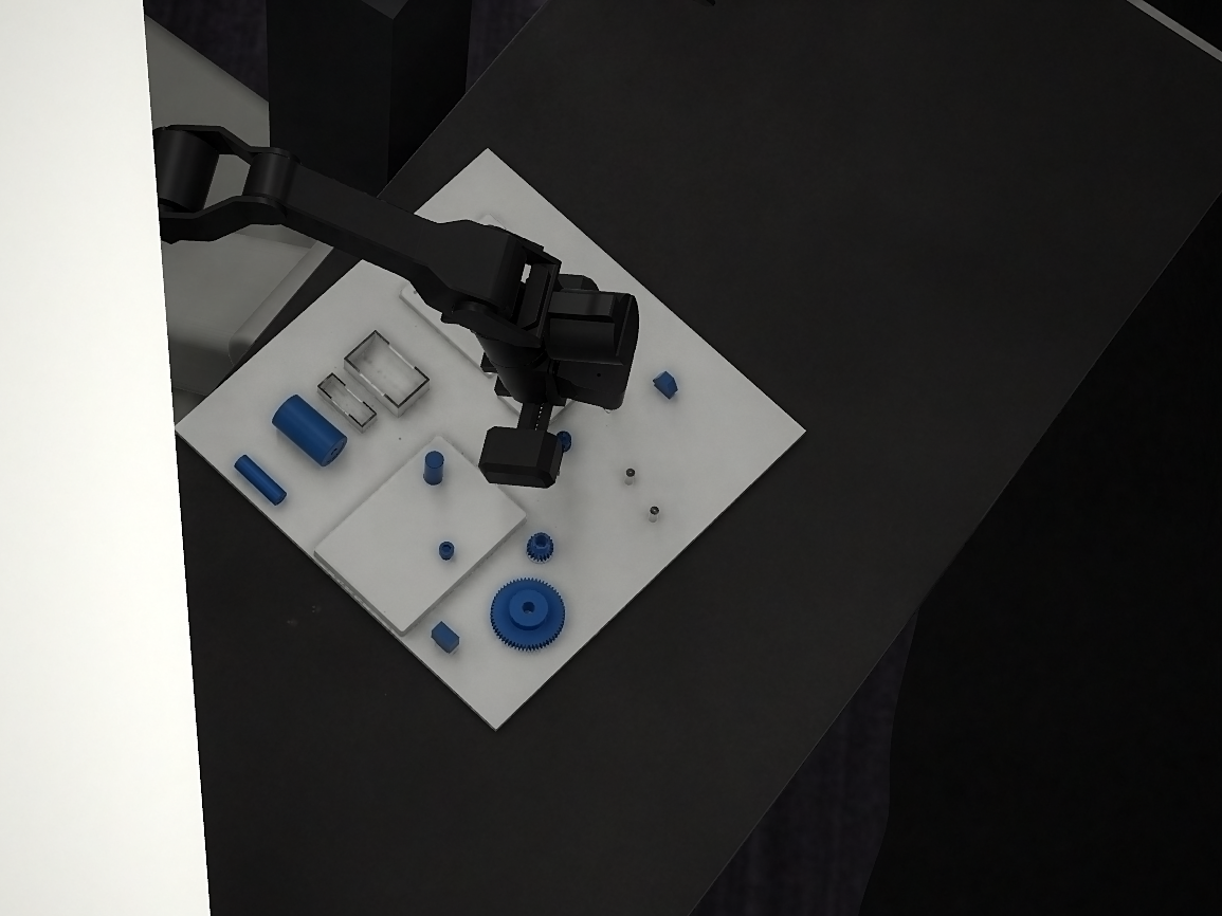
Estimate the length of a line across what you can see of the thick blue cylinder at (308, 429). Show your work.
Physical size ~ 6.5 cm
Edges: (281, 406), (338, 455)
Apparent size = sqrt((338 - 281)**2 + (455 - 406)**2) = 75 px
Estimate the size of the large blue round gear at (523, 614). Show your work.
Physical size ~ 6.3 cm
Edges: (489, 614), (564, 614)
Apparent size = 564 - 489 = 75 px
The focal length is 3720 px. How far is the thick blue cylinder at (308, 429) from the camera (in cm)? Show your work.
Depth = focal length * physical size / apparent size = 3720 * 6.5 / 75 = 322.4 cm
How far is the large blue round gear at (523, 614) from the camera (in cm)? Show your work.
Depth = focal length * physical size / apparent size = 3720 * 6.3 / 75 = 312.5 cm
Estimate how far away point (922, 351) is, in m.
3.26
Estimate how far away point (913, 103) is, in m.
3.35
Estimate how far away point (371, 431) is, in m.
3.18
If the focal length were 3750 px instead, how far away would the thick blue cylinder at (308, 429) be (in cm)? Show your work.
Depth = focal length * physical size / apparent size = 3750 * 6.5 / 75 = 325.0 cm
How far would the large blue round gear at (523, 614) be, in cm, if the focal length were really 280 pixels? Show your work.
Depth = focal length * physical size / apparent size = 280 * 6.3 / 75 = 23.5 cm
